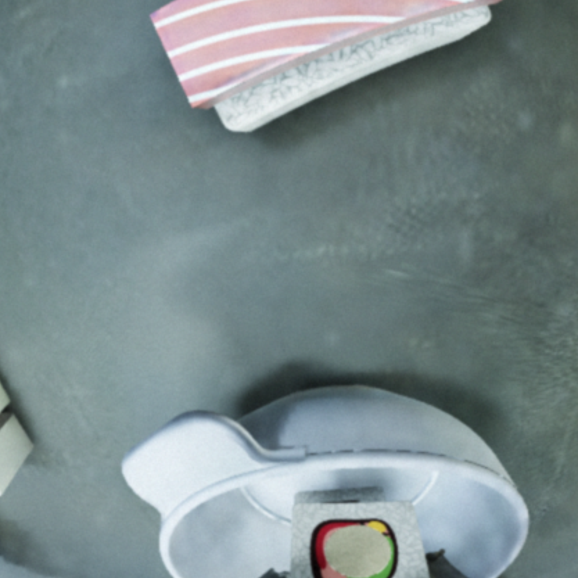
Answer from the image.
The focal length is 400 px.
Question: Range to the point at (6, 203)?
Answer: Somewhere near 117mm.

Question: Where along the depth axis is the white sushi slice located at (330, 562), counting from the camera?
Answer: 88mm or so.

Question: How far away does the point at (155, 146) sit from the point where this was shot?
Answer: The camera is 109mm from the point at (155, 146).

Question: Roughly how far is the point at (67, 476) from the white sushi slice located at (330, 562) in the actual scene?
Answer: Around 153mm, point to point.

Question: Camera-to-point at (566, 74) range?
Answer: The depth is 91mm.

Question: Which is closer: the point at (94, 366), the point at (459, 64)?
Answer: The point at (459, 64) sits closer.

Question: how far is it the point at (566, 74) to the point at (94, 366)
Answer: Estimated: 198mm.

